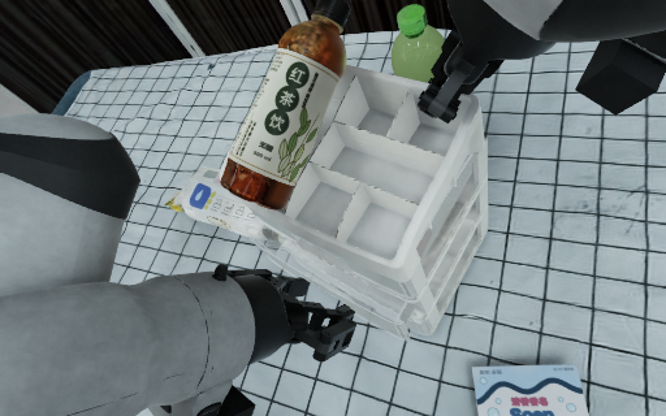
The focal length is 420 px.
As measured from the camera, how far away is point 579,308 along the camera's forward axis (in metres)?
0.460

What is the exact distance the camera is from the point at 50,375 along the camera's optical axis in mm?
198

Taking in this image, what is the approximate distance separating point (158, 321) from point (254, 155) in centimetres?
16.1

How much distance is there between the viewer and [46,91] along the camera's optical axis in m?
1.186

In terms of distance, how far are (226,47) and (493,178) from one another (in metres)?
1.057

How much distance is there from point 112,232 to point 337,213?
18.6 centimetres

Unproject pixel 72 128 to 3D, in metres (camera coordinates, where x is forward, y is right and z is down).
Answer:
(0.267, -0.166, -0.051)

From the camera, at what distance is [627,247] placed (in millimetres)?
473

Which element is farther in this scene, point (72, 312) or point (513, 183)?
point (513, 183)

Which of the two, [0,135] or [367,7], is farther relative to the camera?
[367,7]

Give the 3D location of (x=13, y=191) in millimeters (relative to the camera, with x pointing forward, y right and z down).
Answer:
(240, -182, -9)

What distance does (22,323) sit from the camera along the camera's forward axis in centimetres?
20.2

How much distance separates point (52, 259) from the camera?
0.259 m

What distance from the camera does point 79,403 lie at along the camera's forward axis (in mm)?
208

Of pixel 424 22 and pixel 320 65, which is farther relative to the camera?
pixel 424 22

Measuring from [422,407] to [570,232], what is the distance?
10.59 inches

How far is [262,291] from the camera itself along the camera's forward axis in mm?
348

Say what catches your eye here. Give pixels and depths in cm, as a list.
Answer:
- tea bottle (306, 61): 35.4 cm
